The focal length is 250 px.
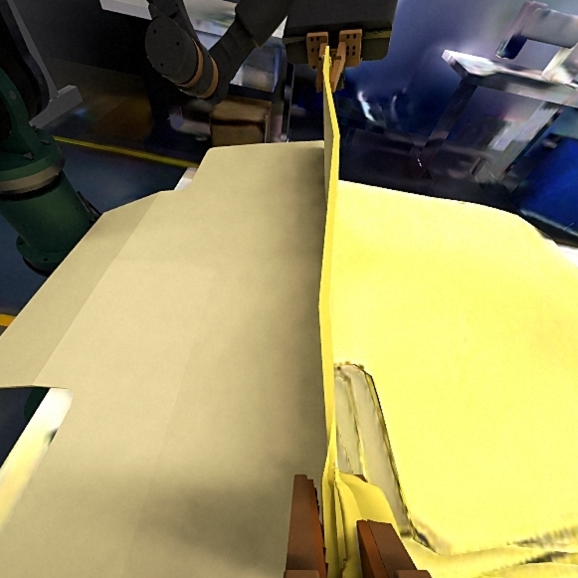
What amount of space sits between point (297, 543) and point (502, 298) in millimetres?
394

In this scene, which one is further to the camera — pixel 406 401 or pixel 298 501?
pixel 406 401

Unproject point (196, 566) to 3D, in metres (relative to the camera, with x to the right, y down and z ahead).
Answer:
(-0.057, 0.170, 0.149)

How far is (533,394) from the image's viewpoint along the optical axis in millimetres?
256

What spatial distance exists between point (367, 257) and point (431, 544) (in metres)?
0.281

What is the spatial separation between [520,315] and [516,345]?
0.171 feet

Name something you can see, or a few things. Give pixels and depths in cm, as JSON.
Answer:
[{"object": "yellow fabric", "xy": [525, 571], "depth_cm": 18.4}]

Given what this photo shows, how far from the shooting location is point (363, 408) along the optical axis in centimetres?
23.3

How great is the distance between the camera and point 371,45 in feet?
1.117

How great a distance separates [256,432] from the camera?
0.190 metres

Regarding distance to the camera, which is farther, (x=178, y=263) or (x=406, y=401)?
(x=178, y=263)

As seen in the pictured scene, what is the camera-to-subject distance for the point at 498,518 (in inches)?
7.45

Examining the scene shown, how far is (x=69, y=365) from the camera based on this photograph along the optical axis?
0.231 m

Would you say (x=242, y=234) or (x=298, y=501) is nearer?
(x=298, y=501)

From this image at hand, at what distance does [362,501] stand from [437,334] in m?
0.261

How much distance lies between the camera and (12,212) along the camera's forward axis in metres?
0.355

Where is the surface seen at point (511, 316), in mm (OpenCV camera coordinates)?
(280, 36, 316)

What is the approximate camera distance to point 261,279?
10.98 inches
